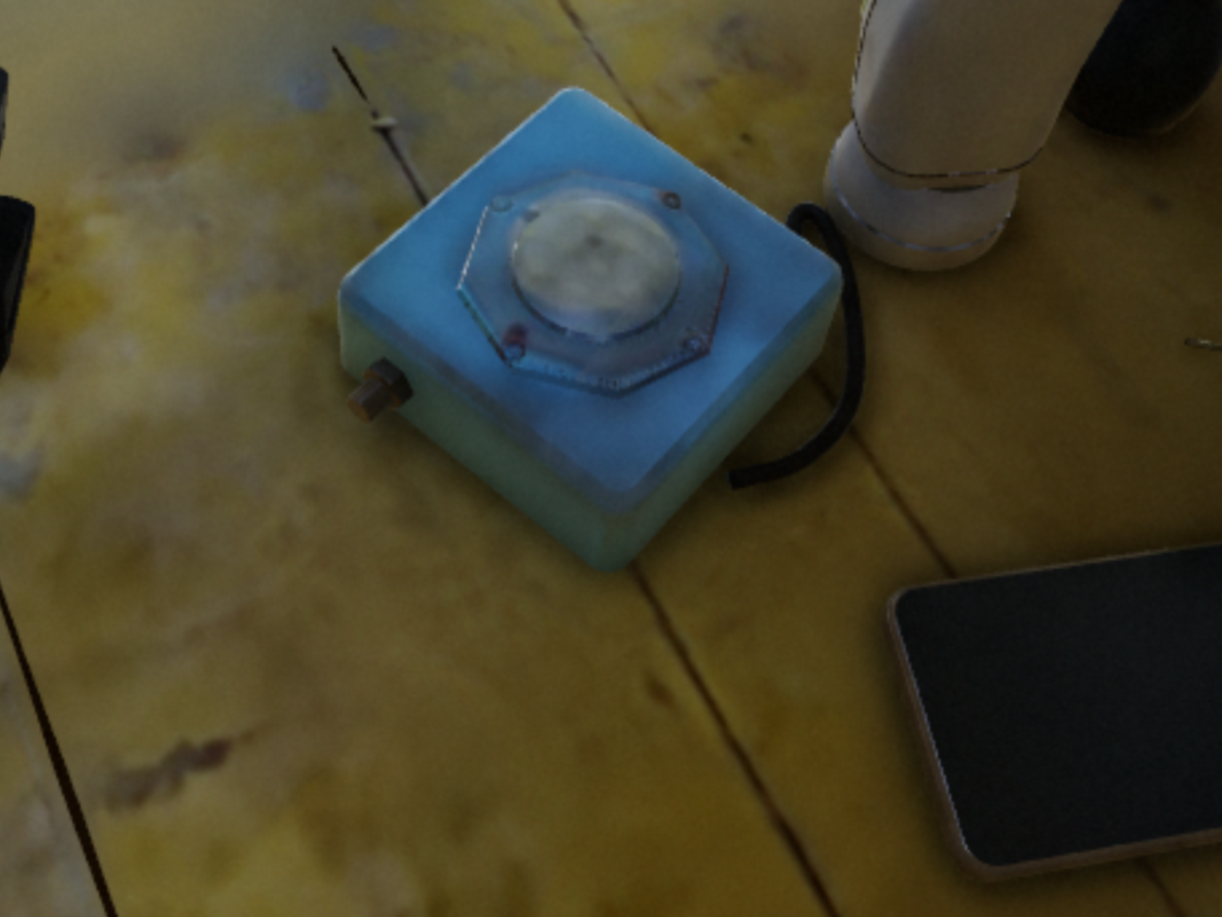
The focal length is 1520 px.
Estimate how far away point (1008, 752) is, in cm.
37.5
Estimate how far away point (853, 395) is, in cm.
42.7
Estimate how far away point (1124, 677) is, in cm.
38.8
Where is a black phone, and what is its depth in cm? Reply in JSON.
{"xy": [1016, 666], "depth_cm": 38.7}
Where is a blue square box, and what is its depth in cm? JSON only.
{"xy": [523, 301], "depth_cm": 39.2}
